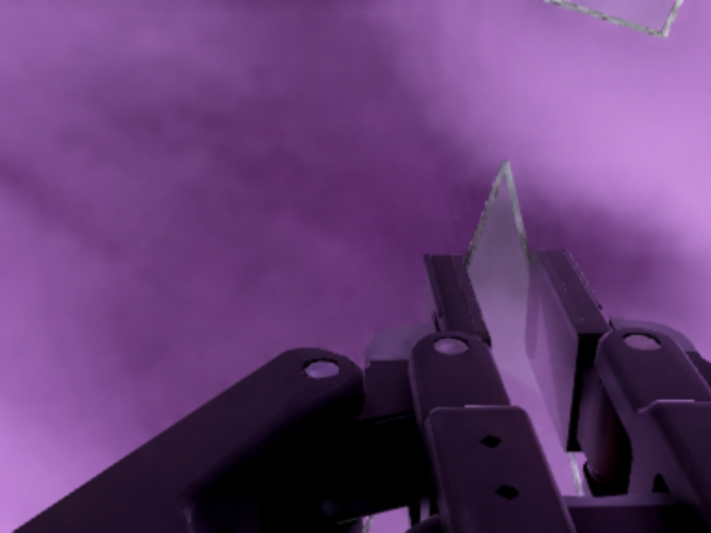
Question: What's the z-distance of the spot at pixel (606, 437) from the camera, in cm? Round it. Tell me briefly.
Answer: Approximately 13 centimeters.

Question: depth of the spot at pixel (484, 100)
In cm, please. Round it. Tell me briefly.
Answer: Roughly 19 centimeters from the viewpoint.

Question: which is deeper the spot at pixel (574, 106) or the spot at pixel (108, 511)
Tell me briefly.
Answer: I think the spot at pixel (574, 106).

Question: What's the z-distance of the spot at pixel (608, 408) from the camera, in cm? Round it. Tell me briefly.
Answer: Somewhere near 13 centimeters.

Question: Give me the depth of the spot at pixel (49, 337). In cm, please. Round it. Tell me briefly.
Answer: 20 centimeters.

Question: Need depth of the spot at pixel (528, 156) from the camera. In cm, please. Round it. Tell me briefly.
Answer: 19 centimeters or so.

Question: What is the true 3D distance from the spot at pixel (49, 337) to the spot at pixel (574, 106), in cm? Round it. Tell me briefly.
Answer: About 13 centimeters, straight-line.

